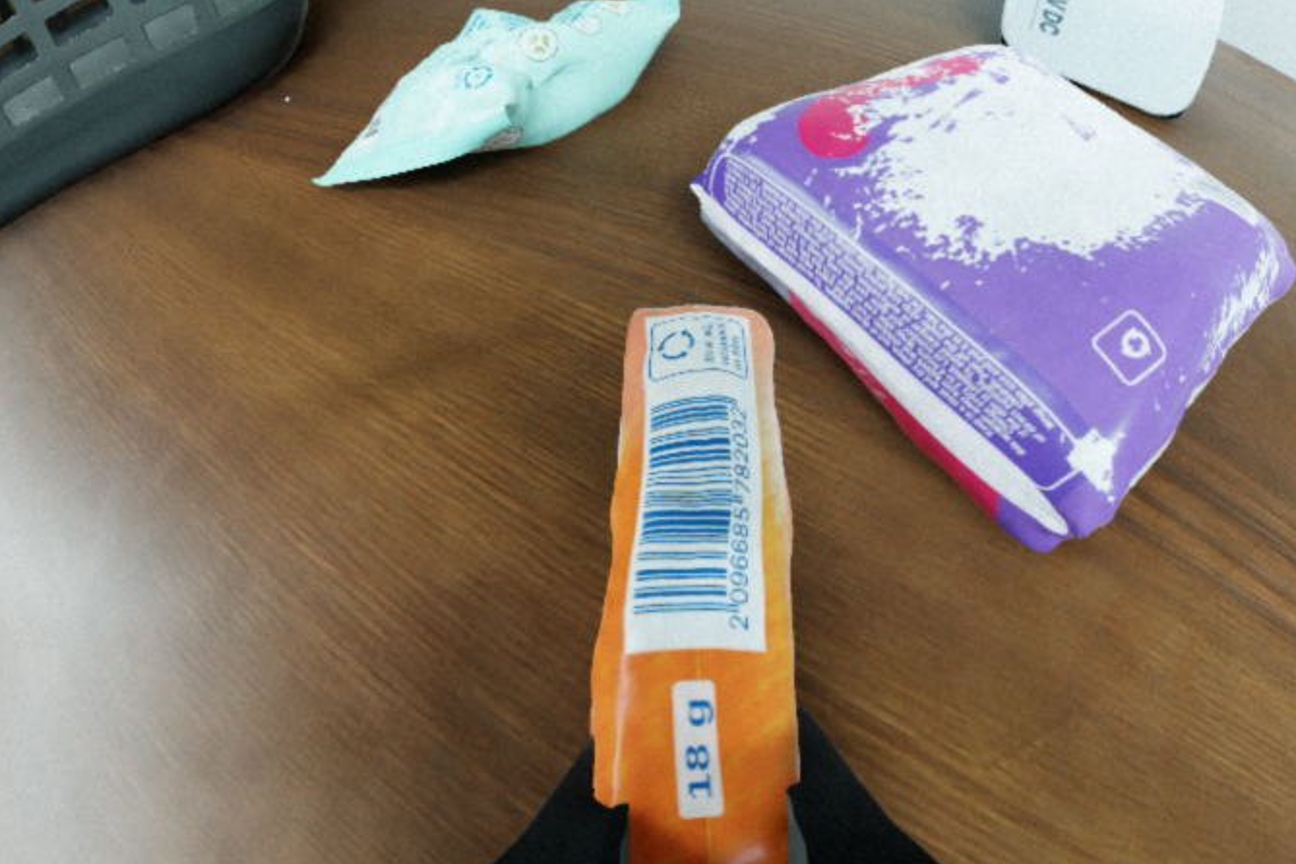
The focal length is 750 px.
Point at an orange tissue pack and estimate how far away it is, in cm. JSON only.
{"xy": [702, 527], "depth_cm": 7.9}
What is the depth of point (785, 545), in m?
0.085
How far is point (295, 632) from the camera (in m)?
0.138
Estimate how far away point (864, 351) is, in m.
0.147
